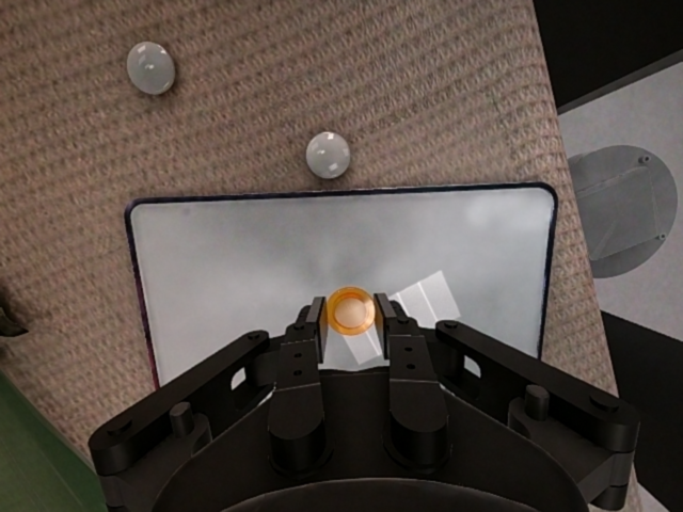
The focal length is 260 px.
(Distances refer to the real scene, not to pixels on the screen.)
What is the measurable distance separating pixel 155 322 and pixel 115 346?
0.04 meters

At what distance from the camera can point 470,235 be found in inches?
7.15

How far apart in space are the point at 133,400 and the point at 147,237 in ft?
0.45

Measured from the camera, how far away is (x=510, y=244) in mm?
183

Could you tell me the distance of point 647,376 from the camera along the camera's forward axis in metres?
0.34

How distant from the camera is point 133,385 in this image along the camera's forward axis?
0.21m

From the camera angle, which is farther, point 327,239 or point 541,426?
point 327,239

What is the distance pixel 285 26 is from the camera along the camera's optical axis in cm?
16.3

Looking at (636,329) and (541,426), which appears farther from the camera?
(636,329)

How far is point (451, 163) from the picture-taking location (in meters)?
0.18

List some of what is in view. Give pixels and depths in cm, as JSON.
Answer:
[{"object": "orange token", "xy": [340, 309], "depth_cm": 15.1}, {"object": "whitish domed disc", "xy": [328, 162], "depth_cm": 16.8}]

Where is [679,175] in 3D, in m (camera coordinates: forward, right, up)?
(0.870, 1.141, 0.272)

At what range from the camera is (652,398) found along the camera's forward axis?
0.31m

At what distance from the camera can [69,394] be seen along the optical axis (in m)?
0.21

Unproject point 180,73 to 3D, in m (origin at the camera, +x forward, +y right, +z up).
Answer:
(0.168, -0.105, 0.119)

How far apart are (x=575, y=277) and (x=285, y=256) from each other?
21.5 centimetres

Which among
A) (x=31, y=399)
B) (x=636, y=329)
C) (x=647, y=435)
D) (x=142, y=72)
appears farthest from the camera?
(x=636, y=329)

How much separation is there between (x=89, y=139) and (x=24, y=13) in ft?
0.26
